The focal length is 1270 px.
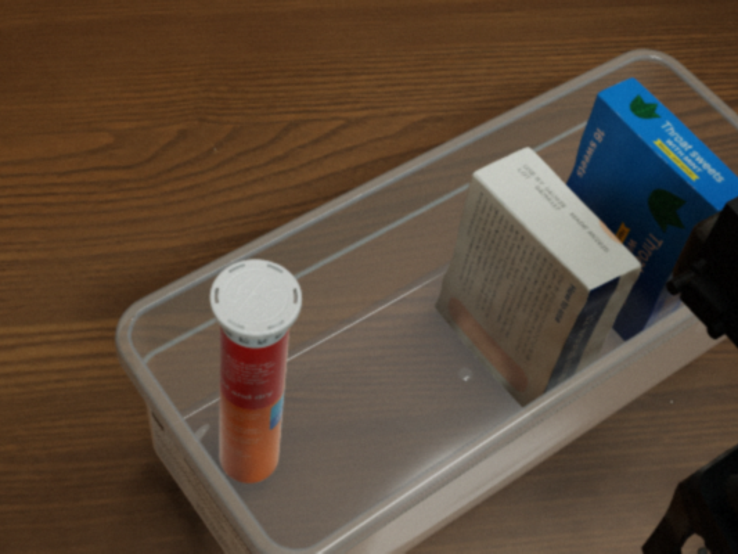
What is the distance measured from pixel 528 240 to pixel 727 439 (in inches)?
6.46

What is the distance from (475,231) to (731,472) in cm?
23.3

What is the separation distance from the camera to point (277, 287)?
0.482 metres

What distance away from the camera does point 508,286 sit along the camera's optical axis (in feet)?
1.892

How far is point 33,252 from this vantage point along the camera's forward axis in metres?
0.649

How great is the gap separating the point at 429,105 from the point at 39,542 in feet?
1.078

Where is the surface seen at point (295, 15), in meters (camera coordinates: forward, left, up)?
(0.764, 0.044, 0.157)

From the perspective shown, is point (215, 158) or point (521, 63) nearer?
point (215, 158)

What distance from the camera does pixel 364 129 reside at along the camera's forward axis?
71.8 centimetres

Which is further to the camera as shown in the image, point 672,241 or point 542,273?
point 672,241

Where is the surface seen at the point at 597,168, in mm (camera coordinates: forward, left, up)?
(609, -110, 52)

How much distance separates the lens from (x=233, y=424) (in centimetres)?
53.9

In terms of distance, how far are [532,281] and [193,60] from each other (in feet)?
0.909

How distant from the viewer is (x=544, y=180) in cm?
56.5

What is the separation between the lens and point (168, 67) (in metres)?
0.730

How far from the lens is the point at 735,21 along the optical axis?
80.0cm
